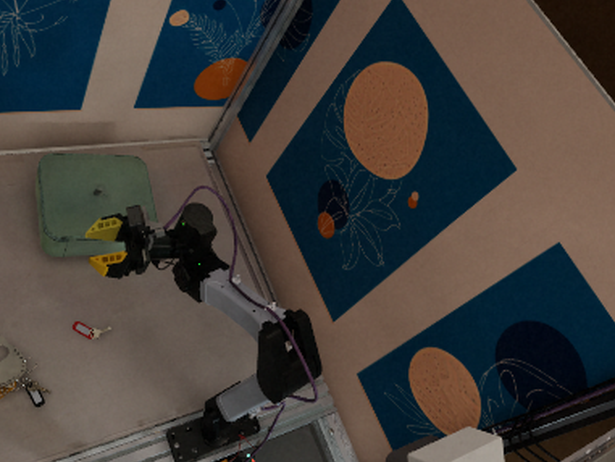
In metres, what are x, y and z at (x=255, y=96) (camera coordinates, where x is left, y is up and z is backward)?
(0.137, 0.355, -1.556)

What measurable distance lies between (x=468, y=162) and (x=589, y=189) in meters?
0.215

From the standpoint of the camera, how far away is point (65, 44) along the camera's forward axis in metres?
1.212

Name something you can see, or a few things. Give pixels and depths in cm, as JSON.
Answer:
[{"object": "silver metal keyring", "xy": [0, 372], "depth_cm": 115.9}]

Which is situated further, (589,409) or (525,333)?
(525,333)

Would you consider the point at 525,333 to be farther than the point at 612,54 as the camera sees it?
Yes

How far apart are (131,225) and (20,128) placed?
0.573m

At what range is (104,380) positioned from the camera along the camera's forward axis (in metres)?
1.252

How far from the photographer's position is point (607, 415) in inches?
35.73

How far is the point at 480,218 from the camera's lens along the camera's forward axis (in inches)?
41.44

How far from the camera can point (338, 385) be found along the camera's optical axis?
145.2cm

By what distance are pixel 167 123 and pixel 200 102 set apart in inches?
4.37

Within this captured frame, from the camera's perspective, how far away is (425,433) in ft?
4.076

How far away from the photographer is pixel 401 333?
4.113 ft

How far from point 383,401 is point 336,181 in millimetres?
482

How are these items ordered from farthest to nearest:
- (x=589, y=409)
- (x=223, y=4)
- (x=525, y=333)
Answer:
1. (x=223, y=4)
2. (x=525, y=333)
3. (x=589, y=409)

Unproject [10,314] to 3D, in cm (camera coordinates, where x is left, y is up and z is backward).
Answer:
(61.2, -16.9, -123.0)

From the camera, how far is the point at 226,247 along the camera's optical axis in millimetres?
1557
